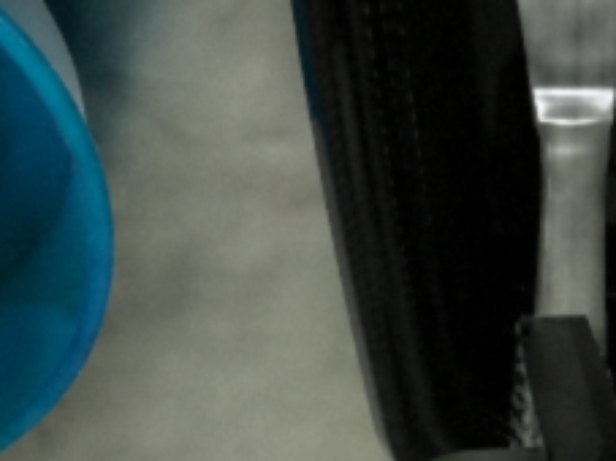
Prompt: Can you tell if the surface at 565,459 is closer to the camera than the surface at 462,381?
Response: Yes

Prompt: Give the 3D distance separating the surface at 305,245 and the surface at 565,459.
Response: 17.7 centimeters

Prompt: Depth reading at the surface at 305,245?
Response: 31.0 centimeters

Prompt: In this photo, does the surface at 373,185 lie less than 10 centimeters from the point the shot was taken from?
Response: No

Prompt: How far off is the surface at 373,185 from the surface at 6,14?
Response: 6.2 centimeters

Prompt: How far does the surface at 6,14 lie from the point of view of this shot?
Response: 23.7 centimeters

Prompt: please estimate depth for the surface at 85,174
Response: 25.0 centimeters

